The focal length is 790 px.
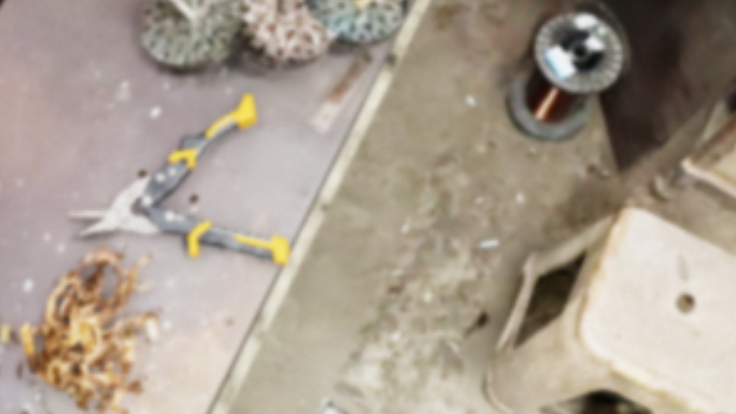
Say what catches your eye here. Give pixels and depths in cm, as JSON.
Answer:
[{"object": "flat metal blade", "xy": [333, 110], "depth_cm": 93.4}, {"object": "beige plastic stool", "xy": [665, 328], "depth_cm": 114.2}]

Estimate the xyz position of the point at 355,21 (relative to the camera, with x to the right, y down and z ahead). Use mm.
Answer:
(-14, -217, 918)

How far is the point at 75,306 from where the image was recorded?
846 millimetres

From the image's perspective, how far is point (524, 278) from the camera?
155.3cm

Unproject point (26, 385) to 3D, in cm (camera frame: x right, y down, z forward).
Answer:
(-36.0, 18.8, 84.7)

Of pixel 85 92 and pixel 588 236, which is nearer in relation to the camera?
pixel 85 92

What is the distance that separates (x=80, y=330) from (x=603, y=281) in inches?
28.64

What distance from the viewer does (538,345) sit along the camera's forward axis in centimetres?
129.6

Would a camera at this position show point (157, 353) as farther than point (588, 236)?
No

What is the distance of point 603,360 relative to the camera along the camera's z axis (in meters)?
1.129

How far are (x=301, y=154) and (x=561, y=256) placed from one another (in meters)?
0.645

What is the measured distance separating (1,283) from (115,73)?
0.273 metres

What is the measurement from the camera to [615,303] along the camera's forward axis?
3.779 feet

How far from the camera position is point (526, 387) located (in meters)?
1.352

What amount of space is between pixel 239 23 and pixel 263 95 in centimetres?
8.8

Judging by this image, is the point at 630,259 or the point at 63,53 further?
the point at 630,259

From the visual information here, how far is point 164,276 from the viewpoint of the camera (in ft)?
2.888

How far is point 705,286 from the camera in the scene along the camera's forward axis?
116.0 centimetres
